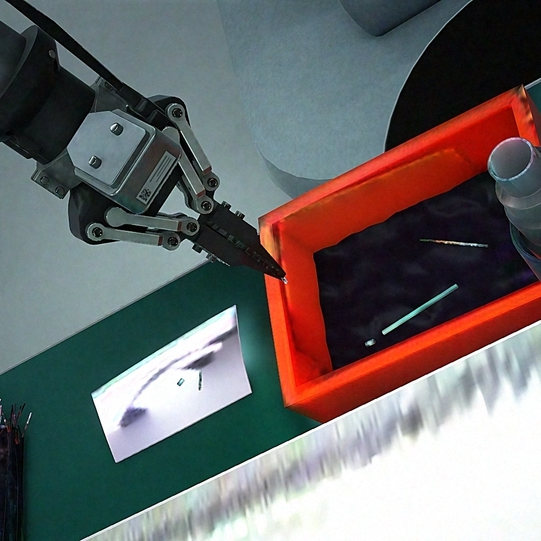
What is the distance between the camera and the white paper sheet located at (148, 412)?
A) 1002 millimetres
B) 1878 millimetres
A

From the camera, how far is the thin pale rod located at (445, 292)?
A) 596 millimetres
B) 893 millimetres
B

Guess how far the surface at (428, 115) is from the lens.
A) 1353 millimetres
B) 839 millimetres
A

